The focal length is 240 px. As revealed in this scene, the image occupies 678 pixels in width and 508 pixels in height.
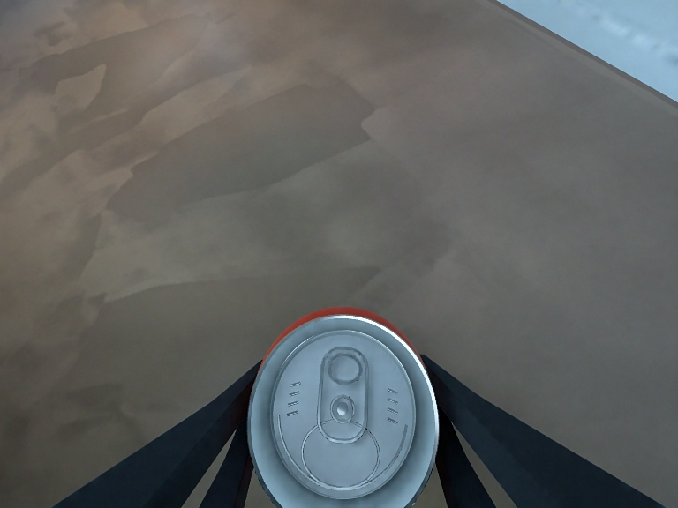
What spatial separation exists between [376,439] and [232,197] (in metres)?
0.259

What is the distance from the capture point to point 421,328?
0.720 ft

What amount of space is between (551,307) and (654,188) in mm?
185

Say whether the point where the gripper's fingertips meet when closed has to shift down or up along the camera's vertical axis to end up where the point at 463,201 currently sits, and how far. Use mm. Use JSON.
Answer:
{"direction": "up", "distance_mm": 106}

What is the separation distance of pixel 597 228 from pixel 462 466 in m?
0.290

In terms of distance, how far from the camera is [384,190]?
0.867ft

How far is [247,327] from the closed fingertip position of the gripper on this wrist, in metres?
0.144

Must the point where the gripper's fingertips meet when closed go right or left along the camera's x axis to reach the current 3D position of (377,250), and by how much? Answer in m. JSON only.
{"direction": "right", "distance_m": 0.037}

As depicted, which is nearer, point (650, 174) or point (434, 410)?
point (434, 410)

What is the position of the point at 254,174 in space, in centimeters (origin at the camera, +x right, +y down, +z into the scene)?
(-9.5, -9.0, 27.5)

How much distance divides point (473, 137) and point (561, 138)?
3.87 inches

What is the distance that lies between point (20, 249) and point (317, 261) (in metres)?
0.309

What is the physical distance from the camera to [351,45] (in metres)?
0.336

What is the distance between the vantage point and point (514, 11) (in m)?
0.349

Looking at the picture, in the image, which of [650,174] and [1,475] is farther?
[650,174]

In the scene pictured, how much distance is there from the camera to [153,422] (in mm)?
202

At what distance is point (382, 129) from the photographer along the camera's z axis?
0.951 ft

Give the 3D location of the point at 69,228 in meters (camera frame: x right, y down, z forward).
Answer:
(-0.286, -0.027, 0.259)

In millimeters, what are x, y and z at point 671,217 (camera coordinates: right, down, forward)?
(335, -37, 246)

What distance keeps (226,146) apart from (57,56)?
1.013 ft

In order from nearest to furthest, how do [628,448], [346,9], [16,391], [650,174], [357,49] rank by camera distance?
1. [628,448]
2. [16,391]
3. [650,174]
4. [357,49]
5. [346,9]

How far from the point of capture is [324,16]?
1.169 ft

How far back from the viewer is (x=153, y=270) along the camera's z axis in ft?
0.796

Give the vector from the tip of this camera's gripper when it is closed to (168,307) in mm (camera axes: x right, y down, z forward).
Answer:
(-163, 0, 123)

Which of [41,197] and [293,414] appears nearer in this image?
[293,414]

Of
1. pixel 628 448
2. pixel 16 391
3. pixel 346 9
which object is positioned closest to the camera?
pixel 628 448

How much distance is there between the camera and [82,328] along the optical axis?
22.7cm
